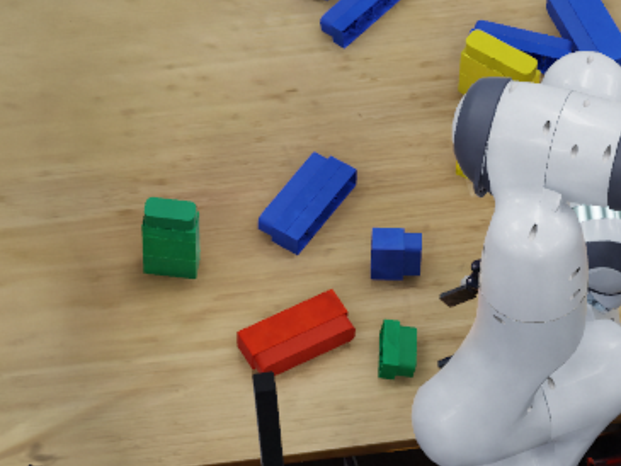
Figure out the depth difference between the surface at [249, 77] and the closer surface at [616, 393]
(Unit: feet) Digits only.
2
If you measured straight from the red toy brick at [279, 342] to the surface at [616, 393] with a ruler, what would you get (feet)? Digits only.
2
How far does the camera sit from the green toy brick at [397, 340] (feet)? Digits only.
15
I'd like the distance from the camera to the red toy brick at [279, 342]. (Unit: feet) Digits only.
15
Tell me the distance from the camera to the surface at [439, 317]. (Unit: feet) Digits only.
15
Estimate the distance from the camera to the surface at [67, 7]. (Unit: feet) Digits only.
16
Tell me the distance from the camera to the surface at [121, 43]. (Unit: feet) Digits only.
16
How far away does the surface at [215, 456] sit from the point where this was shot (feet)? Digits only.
15
